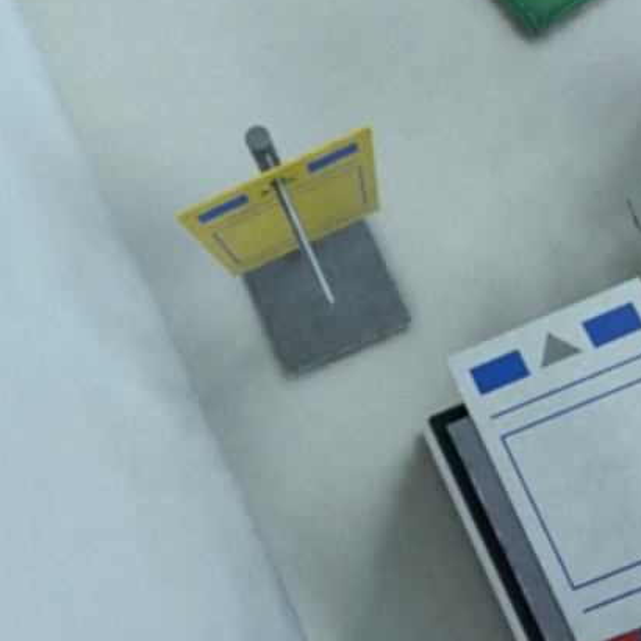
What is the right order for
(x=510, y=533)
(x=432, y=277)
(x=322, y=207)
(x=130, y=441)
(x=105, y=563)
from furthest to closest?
(x=432, y=277) → (x=322, y=207) → (x=510, y=533) → (x=130, y=441) → (x=105, y=563)

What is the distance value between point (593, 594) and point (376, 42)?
39.9cm

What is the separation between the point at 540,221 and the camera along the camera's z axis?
58.9 cm

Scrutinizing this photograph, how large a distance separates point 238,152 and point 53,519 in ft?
1.305

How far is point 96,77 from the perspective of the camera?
63.6cm

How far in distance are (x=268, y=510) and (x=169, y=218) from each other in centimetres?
21.7

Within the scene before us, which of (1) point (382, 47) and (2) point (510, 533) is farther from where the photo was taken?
(1) point (382, 47)

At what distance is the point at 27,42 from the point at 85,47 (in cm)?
5.1

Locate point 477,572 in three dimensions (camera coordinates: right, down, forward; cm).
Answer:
(9.7, 15.7, 56.0)

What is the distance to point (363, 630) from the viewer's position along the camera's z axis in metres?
0.560

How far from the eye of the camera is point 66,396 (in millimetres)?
328

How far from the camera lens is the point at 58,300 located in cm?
37.5

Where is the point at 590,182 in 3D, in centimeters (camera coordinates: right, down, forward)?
(18.2, -9.5, 59.0)

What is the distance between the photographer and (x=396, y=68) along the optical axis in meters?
0.615

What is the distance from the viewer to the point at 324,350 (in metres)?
0.580

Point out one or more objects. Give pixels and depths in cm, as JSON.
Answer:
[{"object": "white slip", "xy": [607, 472], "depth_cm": 41.1}, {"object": "yellow card", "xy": [257, 225], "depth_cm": 45.2}, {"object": "metal stand", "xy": [325, 285], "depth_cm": 38.9}]

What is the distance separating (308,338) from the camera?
58.3 centimetres
